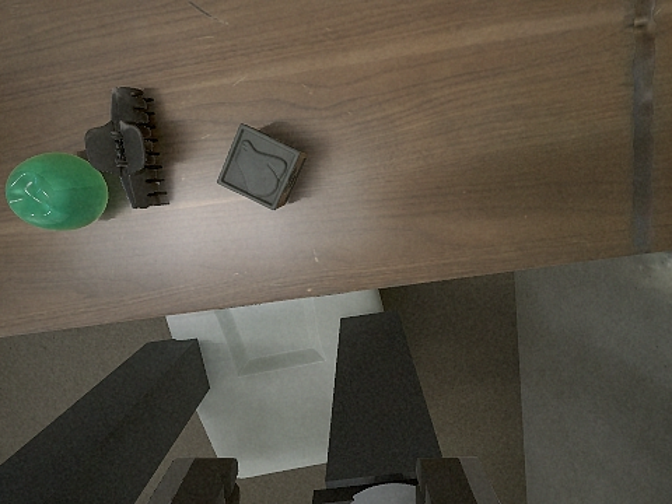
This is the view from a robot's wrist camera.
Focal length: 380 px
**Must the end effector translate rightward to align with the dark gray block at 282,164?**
No

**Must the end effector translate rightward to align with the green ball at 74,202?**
No

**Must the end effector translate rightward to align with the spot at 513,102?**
Yes

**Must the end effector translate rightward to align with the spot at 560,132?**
Yes

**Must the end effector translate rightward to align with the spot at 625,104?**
Yes

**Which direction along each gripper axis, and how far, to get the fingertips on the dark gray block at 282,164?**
Left 4.8 cm, then up 8.5 cm, then forward 23.6 cm

